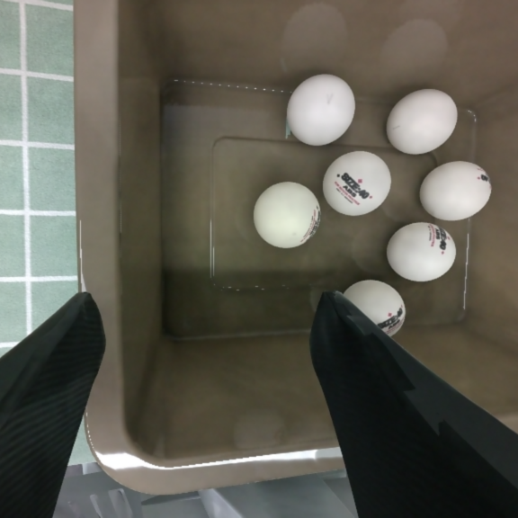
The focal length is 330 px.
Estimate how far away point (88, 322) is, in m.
0.089
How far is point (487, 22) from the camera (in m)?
0.173
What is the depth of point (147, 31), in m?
0.157
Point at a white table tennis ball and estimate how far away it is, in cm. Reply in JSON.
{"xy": [320, 102], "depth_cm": 18.7}
